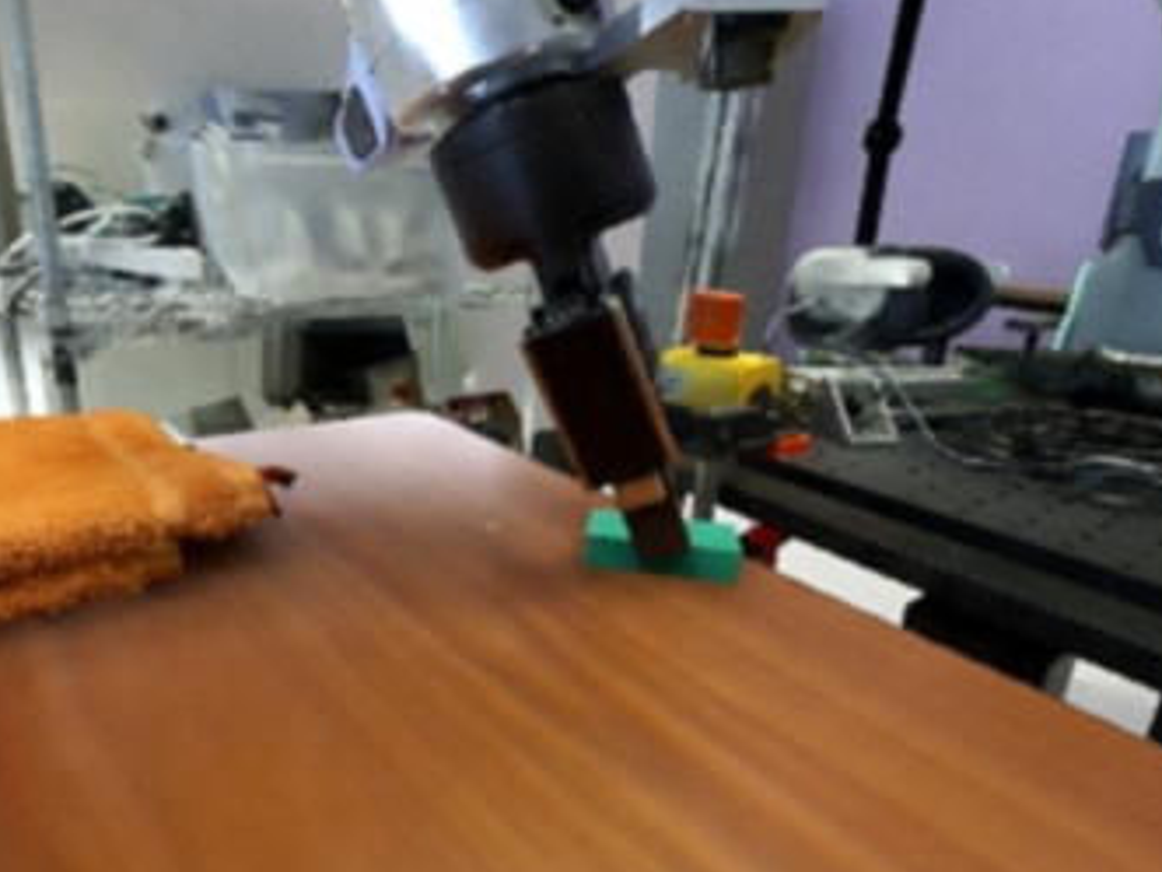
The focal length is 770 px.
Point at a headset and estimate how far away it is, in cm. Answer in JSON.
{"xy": [953, 295], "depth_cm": 72.1}
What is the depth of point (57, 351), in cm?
104.9
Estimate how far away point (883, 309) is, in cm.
61.4
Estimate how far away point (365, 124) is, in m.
0.30
